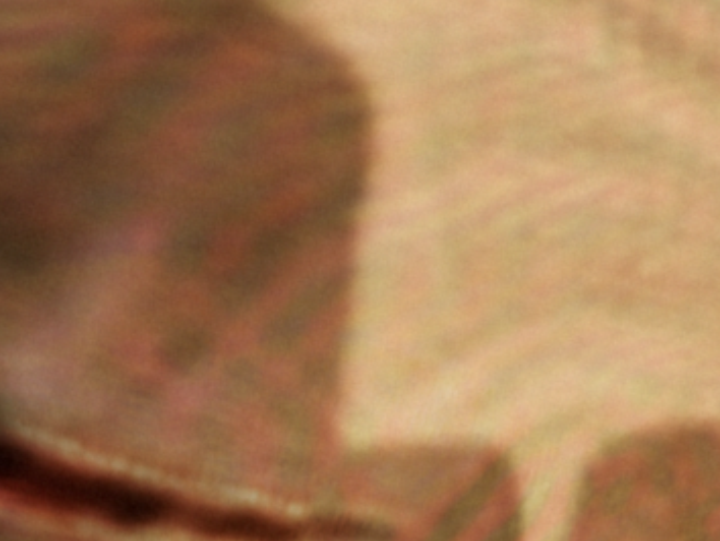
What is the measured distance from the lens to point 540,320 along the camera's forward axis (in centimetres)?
12.6

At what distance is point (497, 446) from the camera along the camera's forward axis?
127 mm

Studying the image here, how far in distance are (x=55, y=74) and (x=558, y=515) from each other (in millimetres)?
80

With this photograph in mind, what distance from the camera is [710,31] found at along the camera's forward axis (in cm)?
12.9

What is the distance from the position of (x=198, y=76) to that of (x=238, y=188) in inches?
0.46

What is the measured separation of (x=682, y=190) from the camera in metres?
0.131

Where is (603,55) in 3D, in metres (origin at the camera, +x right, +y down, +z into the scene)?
(0.028, -0.025, 0.123)

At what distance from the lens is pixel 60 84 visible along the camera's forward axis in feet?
0.326

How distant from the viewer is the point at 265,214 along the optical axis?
10.9 centimetres

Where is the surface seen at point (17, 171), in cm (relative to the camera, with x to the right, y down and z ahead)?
(-3.1, -0.9, 9.9)

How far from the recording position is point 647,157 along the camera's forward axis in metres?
0.128

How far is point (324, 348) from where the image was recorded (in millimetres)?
115

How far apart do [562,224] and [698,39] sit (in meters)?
0.028

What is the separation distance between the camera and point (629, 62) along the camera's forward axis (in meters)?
0.124

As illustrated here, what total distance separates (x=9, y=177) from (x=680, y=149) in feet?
0.257

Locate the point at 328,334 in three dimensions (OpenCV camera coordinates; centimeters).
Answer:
(-0.3, 0.7, 11.5)
